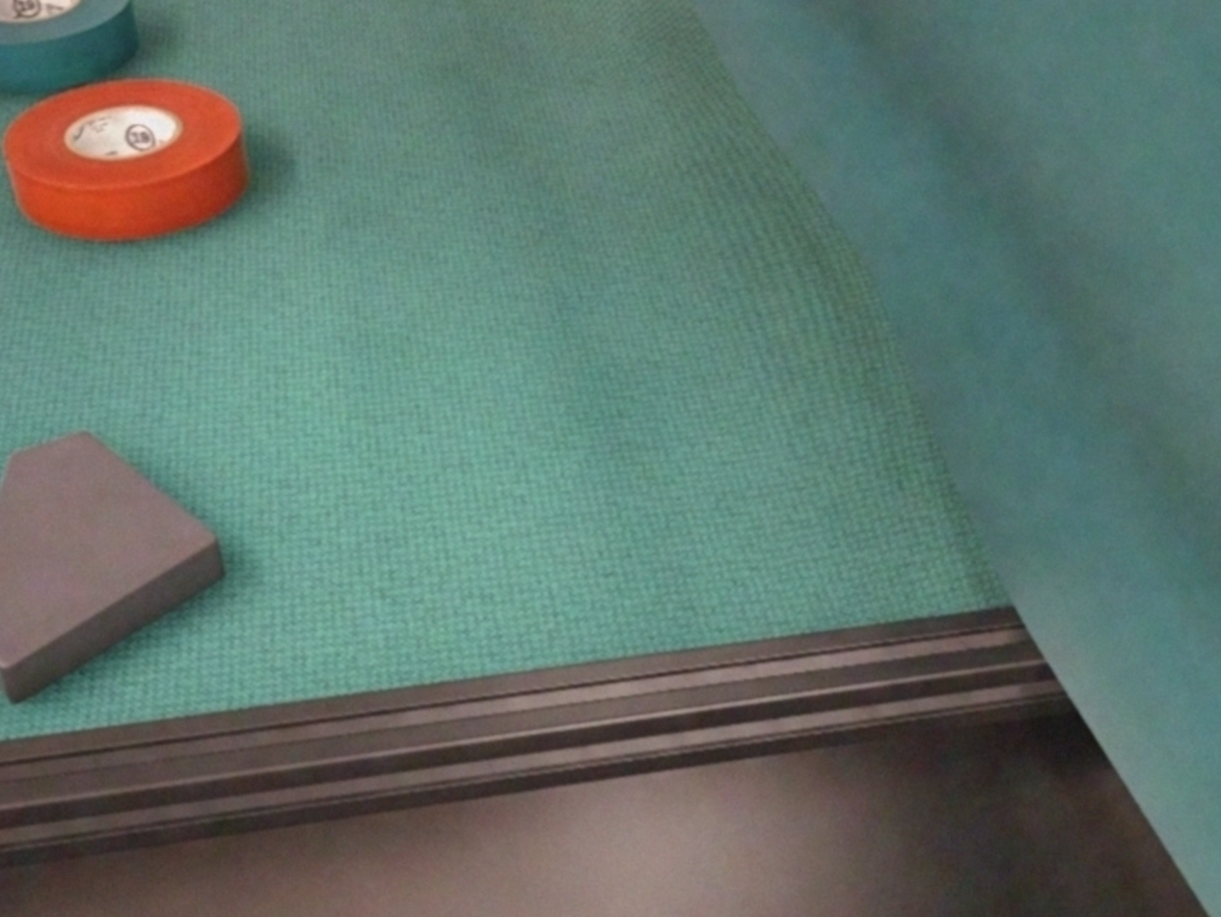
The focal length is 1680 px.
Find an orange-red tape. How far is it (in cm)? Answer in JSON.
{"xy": [123, 186], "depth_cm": 52.4}
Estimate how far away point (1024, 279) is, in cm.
44.1
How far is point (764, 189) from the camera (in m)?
0.563
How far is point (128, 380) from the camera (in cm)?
48.1
